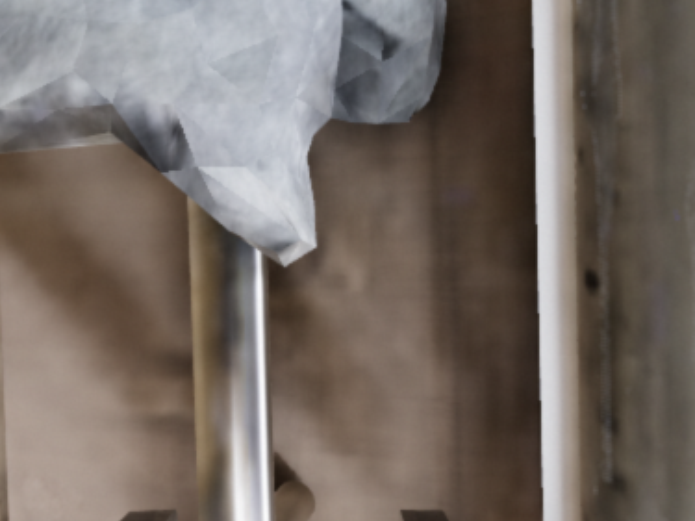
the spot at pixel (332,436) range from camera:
0.115 m.
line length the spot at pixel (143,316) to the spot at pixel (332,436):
0.048 m.
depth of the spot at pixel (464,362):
0.108 m.
